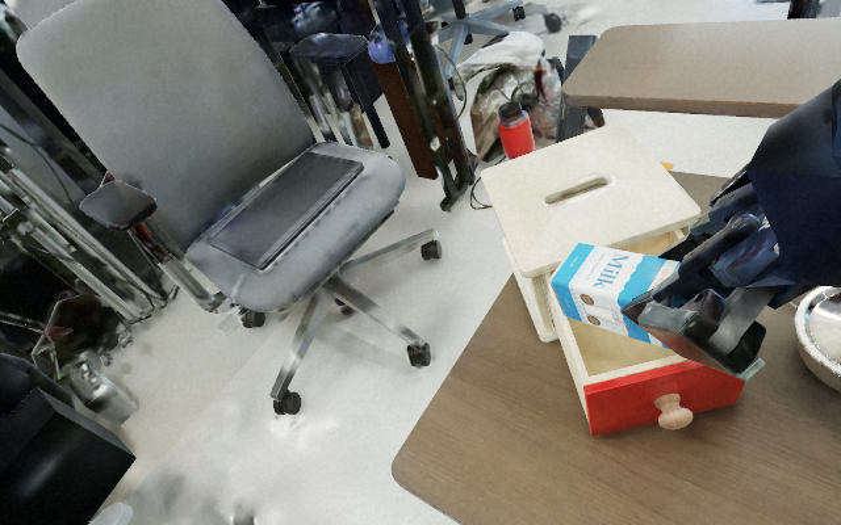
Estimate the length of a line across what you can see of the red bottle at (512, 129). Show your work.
Physical size: about 9.9 cm
Edge pixels: (499, 133), (530, 125)
Size in pixels = sqrt((530 - 499)^2 + (133 - 125)^2) = 32 px
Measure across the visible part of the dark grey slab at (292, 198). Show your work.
Physical size: about 35.6 cm
Edge pixels: (233, 258), (334, 157)
Size in pixels = sqrt((334 - 233)^2 + (258 - 157)^2) = 143 px
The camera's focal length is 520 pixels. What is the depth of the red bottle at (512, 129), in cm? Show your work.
Distance from the camera = focal length * physical size / size in pixels = 520 * 9.9 / 32 = 160.9 cm
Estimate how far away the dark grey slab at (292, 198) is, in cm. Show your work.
Distance from the camera = focal length * physical size / size in pixels = 520 * 35.6 / 143 = 129.5 cm
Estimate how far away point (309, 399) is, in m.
1.432
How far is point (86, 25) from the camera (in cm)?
108.5
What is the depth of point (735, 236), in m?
0.216
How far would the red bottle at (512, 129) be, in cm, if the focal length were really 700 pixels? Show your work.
Distance from the camera = focal length * physical size / size in pixels = 700 * 9.9 / 32 = 216.6 cm
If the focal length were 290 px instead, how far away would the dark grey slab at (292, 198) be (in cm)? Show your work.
Distance from the camera = focal length * physical size / size in pixels = 290 * 35.6 / 143 = 72.2 cm
